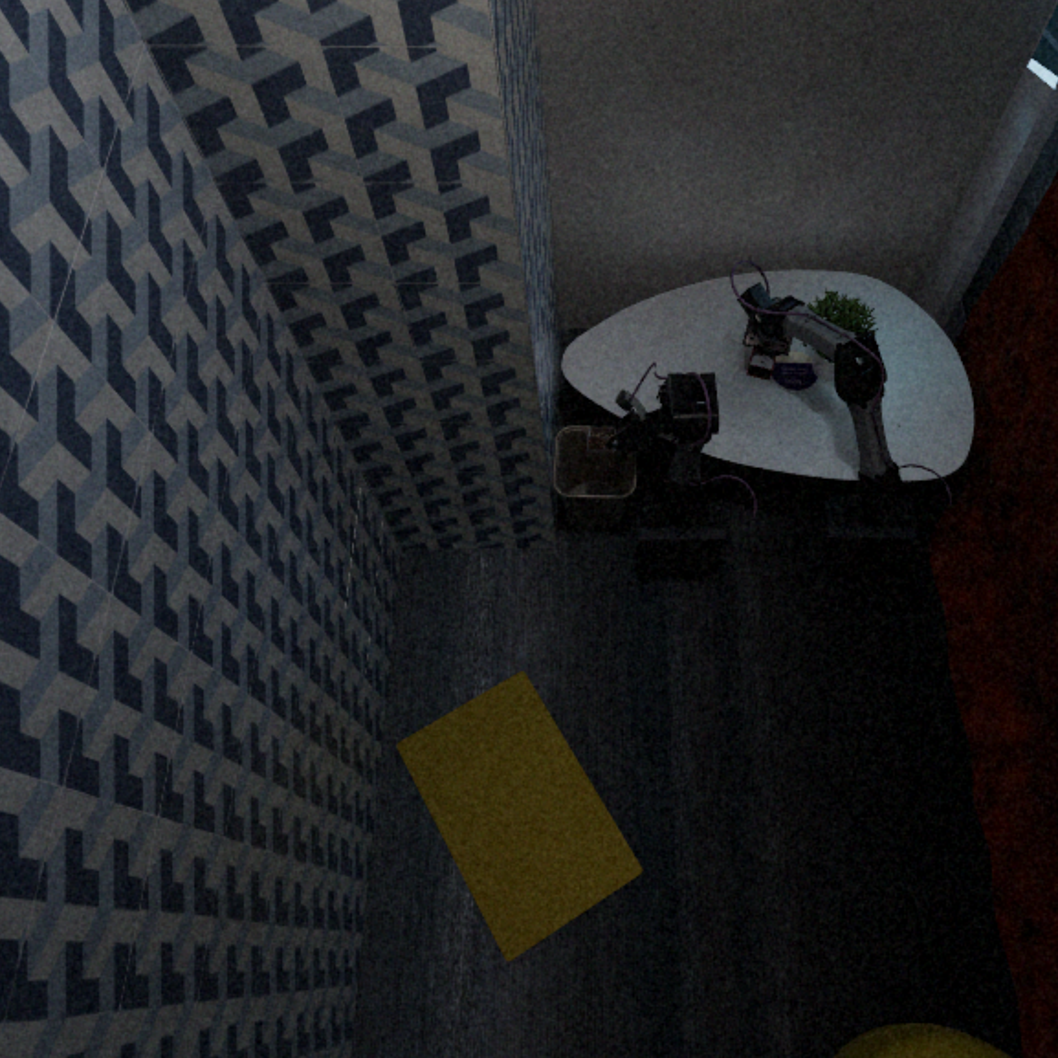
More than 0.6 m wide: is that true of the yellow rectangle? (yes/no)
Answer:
no
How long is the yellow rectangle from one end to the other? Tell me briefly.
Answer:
The maximum extent of the yellow rectangle is roughly 0.56 m.
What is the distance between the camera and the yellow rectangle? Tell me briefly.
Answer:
The yellow rectangle lies at roughly 2.06 m from the camera.
